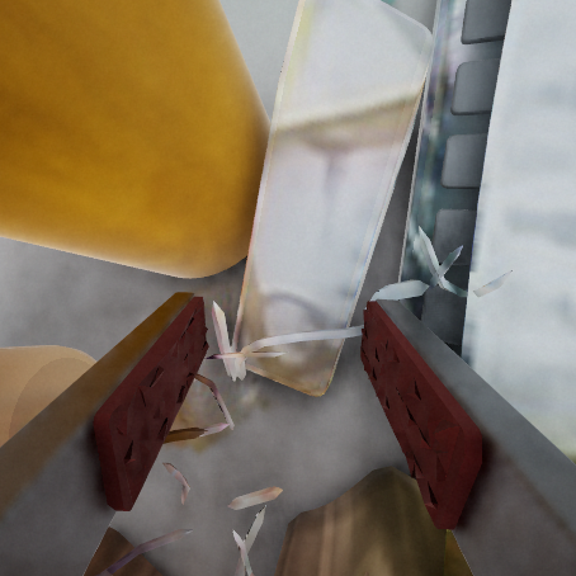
Roughly how far is point (275, 208) from the white packet at (354, 105) in the actual scene?

30 millimetres

For this image, determine the depth of the white packet at (354, 105).

63 millimetres

In the actual world, point (242, 126) is how far from point (358, 277)?

48 millimetres

Report the point-to-point distance between point (194, 492) and point (489, 31).

169 millimetres

the depth at point (275, 208)?

69 millimetres

